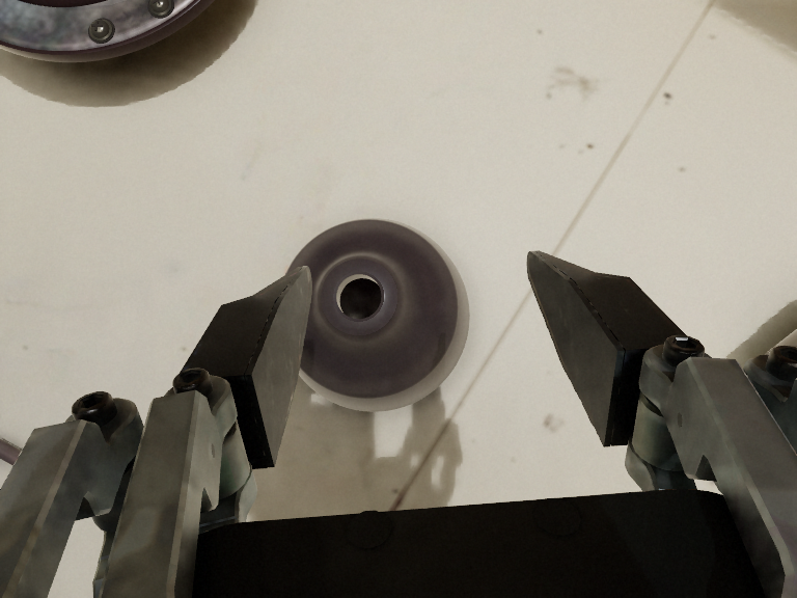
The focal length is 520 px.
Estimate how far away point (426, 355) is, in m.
0.245
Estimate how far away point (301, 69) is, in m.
0.320
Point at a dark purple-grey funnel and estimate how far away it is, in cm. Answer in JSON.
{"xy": [333, 365], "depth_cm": 24.1}
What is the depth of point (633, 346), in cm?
8.3
